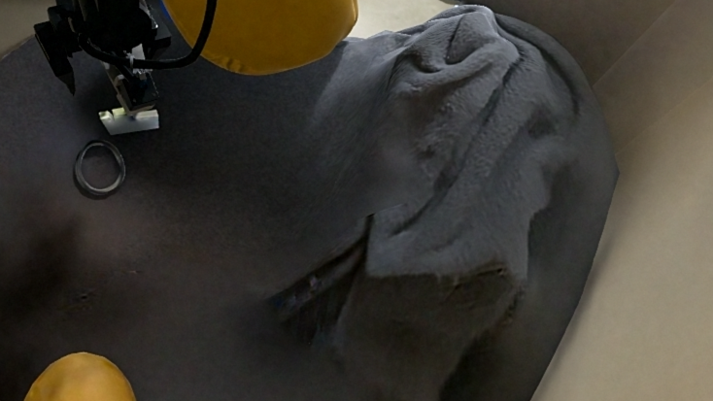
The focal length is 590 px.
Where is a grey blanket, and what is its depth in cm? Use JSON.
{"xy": [484, 94], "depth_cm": 72.2}
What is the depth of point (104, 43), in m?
0.53
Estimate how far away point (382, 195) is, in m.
0.72
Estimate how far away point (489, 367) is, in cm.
62.0
